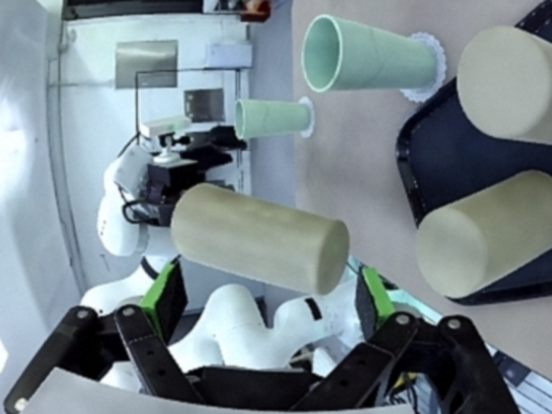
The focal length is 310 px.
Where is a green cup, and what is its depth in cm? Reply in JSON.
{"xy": [284, 117], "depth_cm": 66.9}
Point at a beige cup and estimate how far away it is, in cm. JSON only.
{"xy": [210, 236], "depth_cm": 27.0}
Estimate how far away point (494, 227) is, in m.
0.174
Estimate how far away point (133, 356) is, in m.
0.071
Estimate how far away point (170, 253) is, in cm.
54.9
